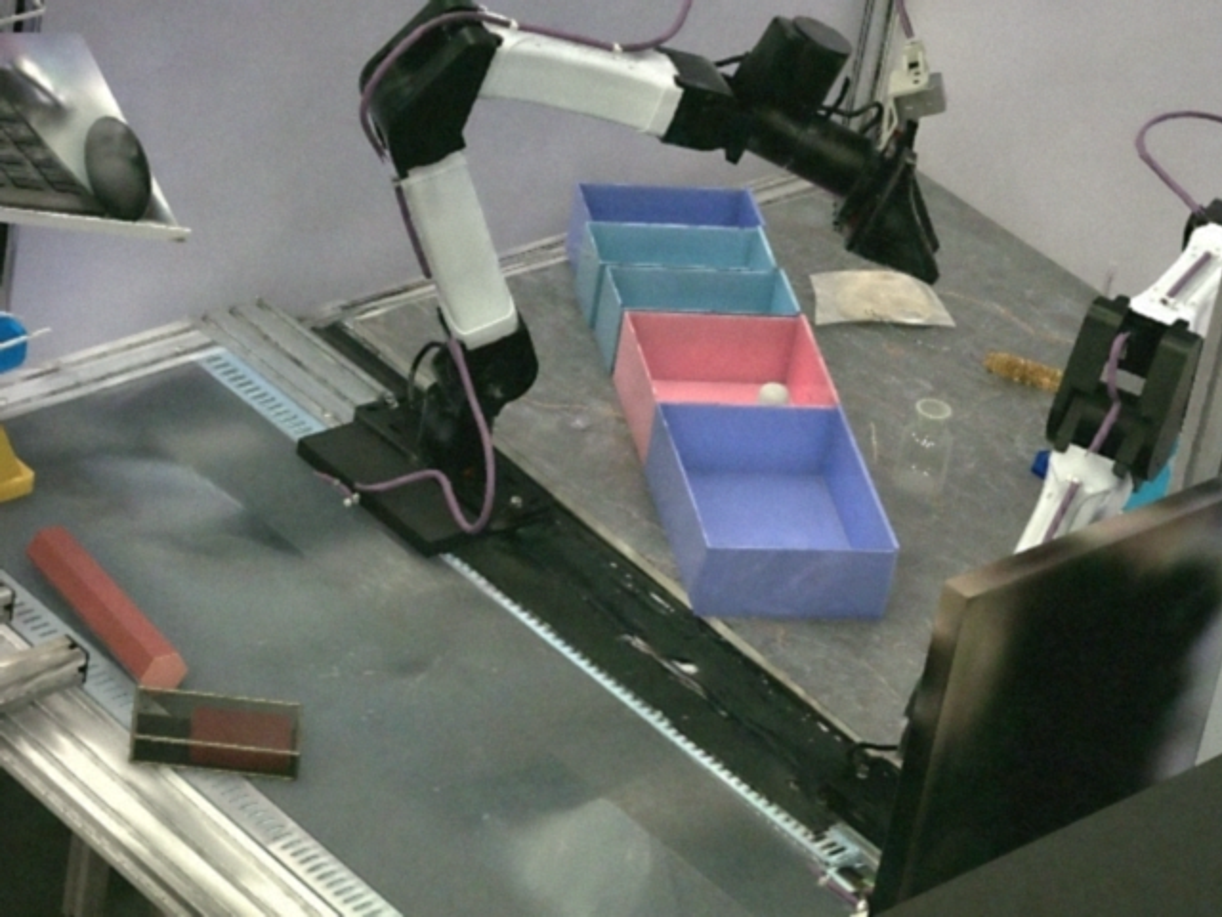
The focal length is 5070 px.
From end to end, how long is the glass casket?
Approx. 0.13 metres.
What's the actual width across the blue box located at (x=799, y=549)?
Approx. 0.21 metres.
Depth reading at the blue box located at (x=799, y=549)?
Approx. 4.24 metres.
